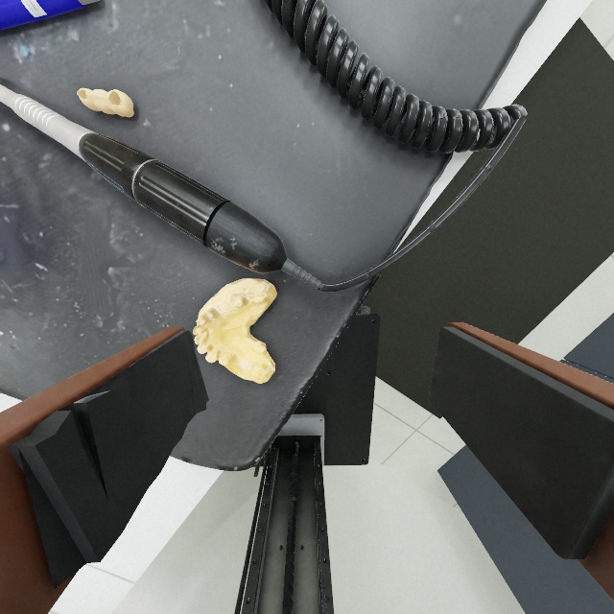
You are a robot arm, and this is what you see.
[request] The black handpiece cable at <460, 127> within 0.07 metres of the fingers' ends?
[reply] No.
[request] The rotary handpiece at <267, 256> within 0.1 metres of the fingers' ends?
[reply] Yes.
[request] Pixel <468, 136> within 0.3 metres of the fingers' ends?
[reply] Yes.
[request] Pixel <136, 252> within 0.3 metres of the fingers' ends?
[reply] Yes.
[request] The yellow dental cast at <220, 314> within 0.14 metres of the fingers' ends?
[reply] Yes.
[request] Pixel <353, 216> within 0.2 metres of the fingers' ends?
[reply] Yes.
